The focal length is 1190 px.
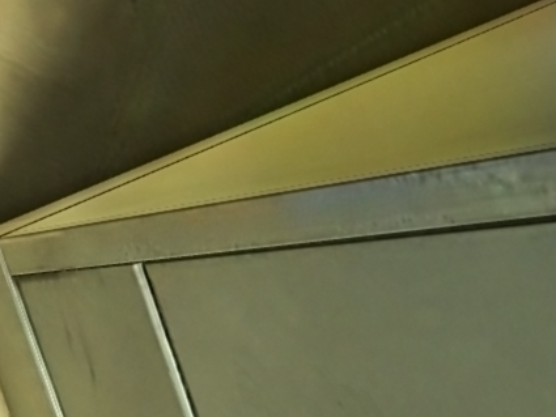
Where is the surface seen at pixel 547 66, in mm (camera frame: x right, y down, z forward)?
(96, -51, 434)

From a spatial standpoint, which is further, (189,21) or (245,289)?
(189,21)

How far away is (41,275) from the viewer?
0.448 metres

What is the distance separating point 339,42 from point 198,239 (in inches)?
12.37

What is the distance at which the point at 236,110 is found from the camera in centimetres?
60.8

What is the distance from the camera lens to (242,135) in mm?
552

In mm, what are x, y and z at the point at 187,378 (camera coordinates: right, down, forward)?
(-31, 58, 405)

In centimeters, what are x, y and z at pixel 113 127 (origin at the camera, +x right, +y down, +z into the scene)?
(-7.7, -3.8, 55.4)

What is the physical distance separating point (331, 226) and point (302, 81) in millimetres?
319

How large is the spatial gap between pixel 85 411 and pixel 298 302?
14.2 cm

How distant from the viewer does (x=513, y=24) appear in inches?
26.76

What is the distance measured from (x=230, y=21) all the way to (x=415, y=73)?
0.102 metres

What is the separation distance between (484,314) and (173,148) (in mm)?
295

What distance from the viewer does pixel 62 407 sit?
47.0 cm

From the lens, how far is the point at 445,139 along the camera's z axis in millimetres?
341

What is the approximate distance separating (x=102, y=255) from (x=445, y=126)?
0.128 meters

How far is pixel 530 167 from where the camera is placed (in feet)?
0.927

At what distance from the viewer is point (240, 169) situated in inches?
16.81

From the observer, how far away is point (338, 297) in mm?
341
